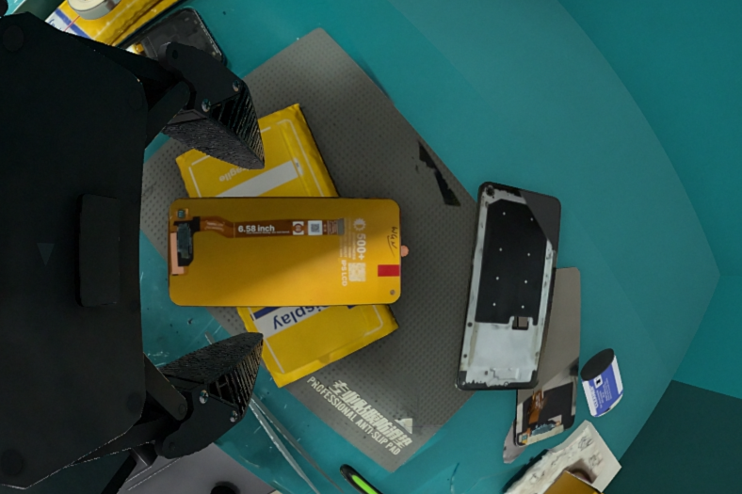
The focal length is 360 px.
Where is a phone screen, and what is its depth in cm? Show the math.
Location: (206, 255)
Opposite edges: (288, 196), (288, 306)
Size in the image = 306 - 196 = 110 px
True size: about 7.0 cm
Distance = focal length * true size / size in the image = 360 * 7.0 / 110 = 22.9 cm
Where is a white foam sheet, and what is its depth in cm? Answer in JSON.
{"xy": [580, 463], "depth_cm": 29.7}
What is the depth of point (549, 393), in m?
0.29
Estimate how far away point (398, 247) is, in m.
0.24
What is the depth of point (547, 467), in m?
0.28
